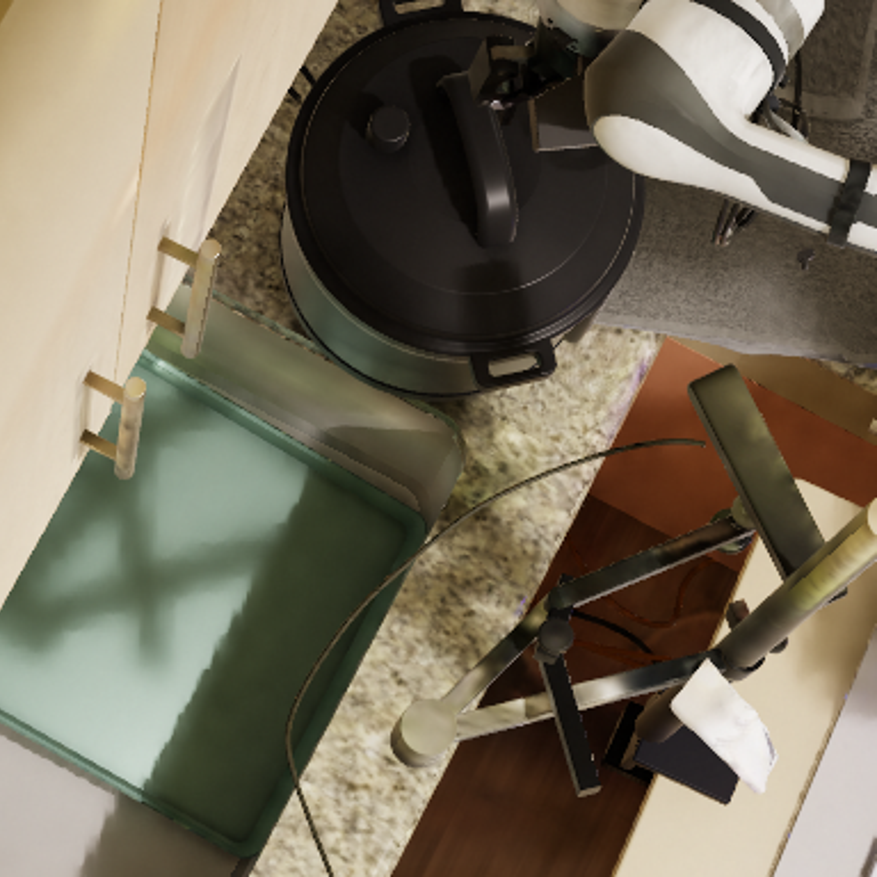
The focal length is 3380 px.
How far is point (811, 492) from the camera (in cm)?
276.8
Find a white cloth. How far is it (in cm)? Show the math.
Pixel: (706, 688)
Edges: (687, 683), (771, 766)
Apparent size = sqrt((771 - 687)^2 + (766 - 683)^2) = 118 px
Actual size: about 8.3 cm
Depth = focal length * actual size / apparent size = 3380 * 8.3 / 118 = 237.7 cm
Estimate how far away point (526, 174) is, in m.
2.538
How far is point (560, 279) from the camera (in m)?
2.538
